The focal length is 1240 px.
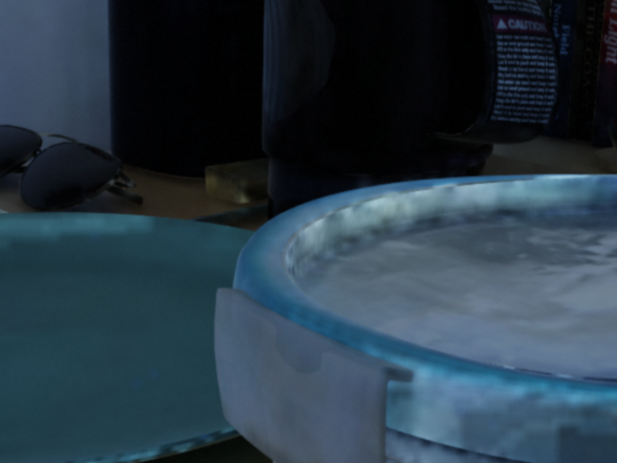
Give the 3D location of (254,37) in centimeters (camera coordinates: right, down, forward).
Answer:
(-3.1, -11.0, 70.3)

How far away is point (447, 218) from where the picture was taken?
13.11 inches

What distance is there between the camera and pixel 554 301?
0.906 feet

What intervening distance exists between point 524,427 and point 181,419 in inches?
7.24

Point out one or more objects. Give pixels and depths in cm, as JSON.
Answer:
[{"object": "sunglasses", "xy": [1, 155], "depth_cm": 68.9}, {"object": "small yellowish block", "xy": [246, 186], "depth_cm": 66.2}]

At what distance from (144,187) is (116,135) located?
6.7 centimetres

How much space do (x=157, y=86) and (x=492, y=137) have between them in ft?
0.925

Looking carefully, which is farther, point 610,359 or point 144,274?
point 144,274

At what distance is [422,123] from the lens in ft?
1.675

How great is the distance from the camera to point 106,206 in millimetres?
653

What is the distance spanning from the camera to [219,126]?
70.6cm

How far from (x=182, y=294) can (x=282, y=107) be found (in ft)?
0.306

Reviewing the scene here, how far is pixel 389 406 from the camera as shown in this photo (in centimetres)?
21.2

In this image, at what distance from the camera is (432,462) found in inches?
8.29

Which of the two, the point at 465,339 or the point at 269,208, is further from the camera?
the point at 269,208

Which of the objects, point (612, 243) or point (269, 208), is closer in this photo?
point (612, 243)

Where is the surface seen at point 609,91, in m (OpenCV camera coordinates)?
(0.178, -0.082, 0.731)

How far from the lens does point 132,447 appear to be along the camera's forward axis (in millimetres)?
335
